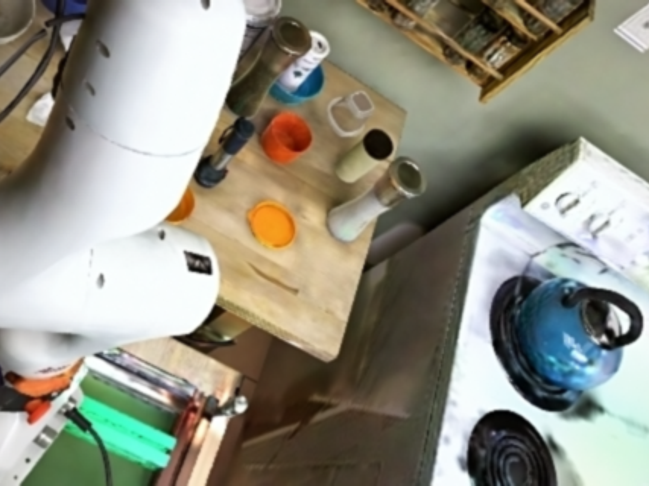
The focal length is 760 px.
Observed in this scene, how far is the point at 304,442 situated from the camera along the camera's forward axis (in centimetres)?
160.5

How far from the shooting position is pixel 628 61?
1.253 metres

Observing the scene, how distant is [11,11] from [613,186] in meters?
0.976

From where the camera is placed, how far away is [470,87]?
54.30 inches

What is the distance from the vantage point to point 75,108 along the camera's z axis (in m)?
0.484

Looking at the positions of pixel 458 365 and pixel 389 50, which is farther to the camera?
pixel 389 50

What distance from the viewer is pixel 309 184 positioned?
124.9cm

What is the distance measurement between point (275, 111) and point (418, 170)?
29.3 cm

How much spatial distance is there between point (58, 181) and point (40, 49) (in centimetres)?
65.8

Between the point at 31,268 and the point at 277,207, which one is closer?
the point at 31,268

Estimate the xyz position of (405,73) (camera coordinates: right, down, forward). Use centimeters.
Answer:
(14.7, -31.0, 139.0)

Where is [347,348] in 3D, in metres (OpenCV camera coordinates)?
(0.050, 0.233, 1.668)

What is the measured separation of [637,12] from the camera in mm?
1171

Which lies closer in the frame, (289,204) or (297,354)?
(289,204)

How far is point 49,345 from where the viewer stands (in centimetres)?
70.1

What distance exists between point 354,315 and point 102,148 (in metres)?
1.275

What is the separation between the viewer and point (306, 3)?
4.310 feet
